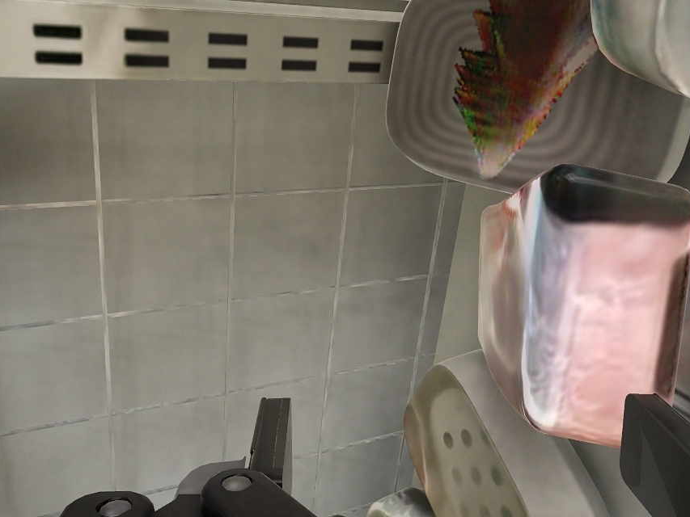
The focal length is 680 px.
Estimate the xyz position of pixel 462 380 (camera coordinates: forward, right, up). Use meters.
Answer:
(0.350, 0.060, -0.063)

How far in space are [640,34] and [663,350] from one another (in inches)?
3.69

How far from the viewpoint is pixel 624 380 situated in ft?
0.689

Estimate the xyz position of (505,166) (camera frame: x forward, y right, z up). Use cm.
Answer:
(27.2, 6.4, 3.7)

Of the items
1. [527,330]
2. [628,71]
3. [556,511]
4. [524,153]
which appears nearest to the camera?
[628,71]

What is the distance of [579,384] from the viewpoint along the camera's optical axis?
0.695 feet

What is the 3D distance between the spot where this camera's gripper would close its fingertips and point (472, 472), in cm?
20.3

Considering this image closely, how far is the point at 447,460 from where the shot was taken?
1.235 feet

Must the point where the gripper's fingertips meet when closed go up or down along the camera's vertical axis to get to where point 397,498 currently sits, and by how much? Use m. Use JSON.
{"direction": "down", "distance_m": 0.117}

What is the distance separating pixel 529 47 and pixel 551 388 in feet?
0.430

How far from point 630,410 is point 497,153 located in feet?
0.463

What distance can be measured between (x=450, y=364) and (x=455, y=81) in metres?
0.151

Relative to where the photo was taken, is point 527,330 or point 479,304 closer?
point 527,330

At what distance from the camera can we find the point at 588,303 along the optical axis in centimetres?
21.0

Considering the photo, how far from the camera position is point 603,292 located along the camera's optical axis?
8.25 inches

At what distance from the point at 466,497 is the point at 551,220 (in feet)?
0.671

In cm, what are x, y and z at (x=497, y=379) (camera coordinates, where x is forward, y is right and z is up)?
(26.4, 5.9, -4.7)

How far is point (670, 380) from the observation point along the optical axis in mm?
209

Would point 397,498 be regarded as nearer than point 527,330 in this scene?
No

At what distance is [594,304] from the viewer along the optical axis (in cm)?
21.0

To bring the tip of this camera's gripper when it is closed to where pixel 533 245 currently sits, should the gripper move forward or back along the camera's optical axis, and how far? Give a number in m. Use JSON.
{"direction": "forward", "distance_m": 0.054}

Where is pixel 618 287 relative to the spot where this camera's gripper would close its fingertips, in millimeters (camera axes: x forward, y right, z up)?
(40, 58, 31)

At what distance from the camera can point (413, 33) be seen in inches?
11.73

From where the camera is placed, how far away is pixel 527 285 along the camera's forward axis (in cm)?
22.7

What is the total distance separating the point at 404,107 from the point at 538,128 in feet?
0.219

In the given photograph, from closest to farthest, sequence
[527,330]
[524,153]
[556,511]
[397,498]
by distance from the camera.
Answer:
[527,330] → [524,153] → [556,511] → [397,498]

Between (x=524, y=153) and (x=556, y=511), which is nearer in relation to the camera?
(x=524, y=153)
